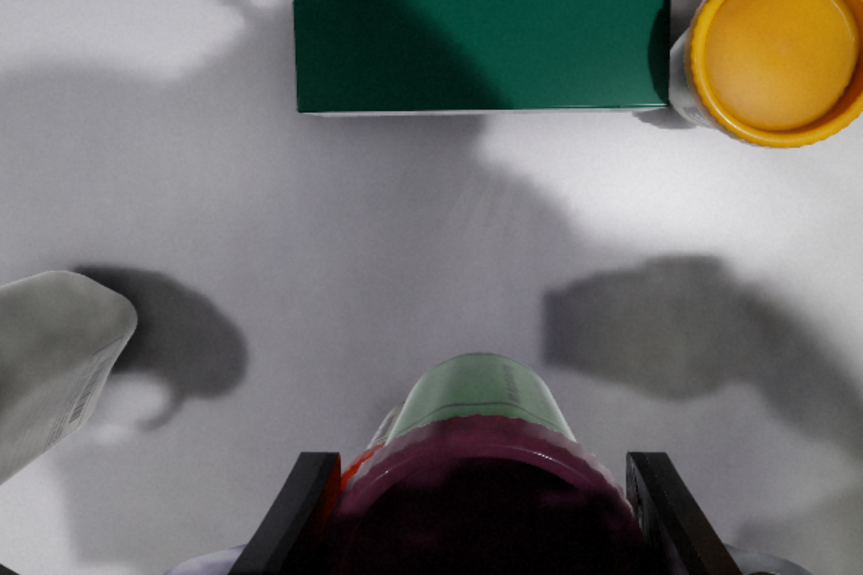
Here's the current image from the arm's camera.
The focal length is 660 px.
**Question:** How far away is the green block located at (338, 59) from the hand's fingertips?
A: 7.1 inches
B: 5.1 inches
**Answer:** B

**Question:** Determine the axial distance between the fingertips and the bottle located at (50, 350).
A: 1.4 inches
B: 2.6 inches
**Answer:** B

**Question:** Should the end effector go left or right so it's aligned with the bottle located at (50, 350)?
A: left
B: right
**Answer:** A

